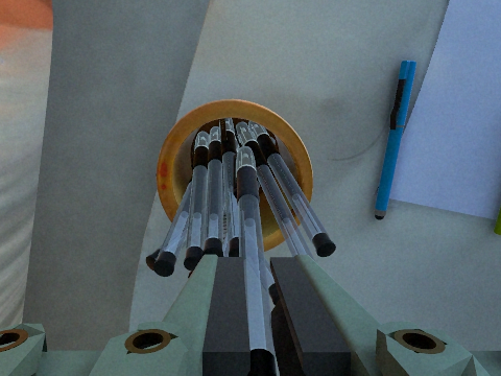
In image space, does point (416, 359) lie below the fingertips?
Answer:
Yes.
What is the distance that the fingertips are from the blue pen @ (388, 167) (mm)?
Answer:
I estimate 252 mm.
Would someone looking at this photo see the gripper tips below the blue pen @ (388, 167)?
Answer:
Yes.
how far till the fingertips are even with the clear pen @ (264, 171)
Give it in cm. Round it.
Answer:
Still 12 cm.
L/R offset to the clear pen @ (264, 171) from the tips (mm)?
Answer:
About 13 mm to the right.
